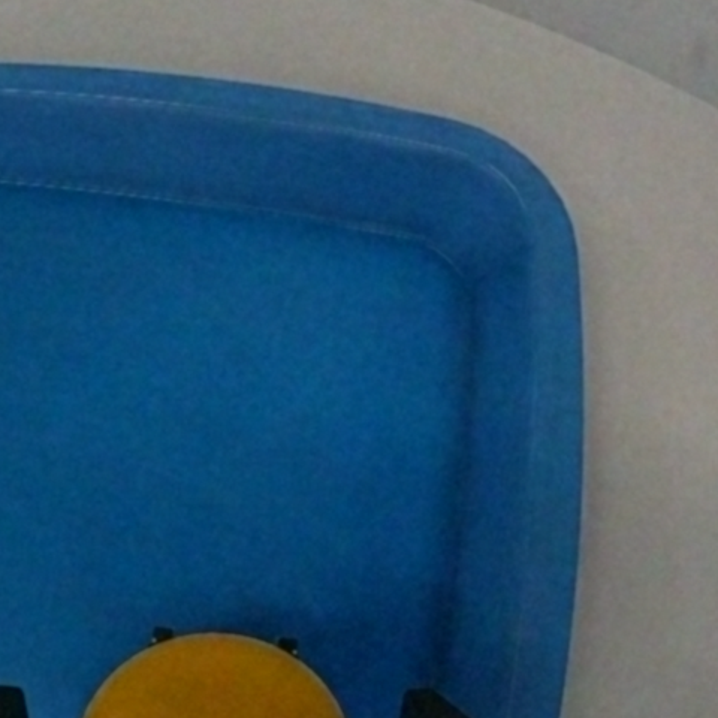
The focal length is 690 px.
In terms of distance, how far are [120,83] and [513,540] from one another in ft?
0.53

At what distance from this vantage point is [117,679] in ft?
0.27

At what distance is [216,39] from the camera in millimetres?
239

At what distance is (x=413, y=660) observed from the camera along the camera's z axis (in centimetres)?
16.5

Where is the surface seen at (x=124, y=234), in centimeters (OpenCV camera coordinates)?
(-6.9, -3.8, 19.7)

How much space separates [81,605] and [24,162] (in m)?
0.14

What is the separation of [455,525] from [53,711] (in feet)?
0.38

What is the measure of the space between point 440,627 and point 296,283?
0.10m

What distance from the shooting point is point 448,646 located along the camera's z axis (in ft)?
0.54

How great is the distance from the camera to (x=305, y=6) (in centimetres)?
25.4

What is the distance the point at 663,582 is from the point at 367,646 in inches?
3.67

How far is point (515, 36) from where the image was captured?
0.27 m

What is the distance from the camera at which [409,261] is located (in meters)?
0.21

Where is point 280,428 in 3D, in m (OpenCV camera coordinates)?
(-0.021, 0.019, 0.182)

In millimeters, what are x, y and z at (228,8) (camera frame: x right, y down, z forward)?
(-47, -140, 248)

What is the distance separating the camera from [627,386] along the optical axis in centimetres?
21.1

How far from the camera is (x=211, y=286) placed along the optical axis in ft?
0.64
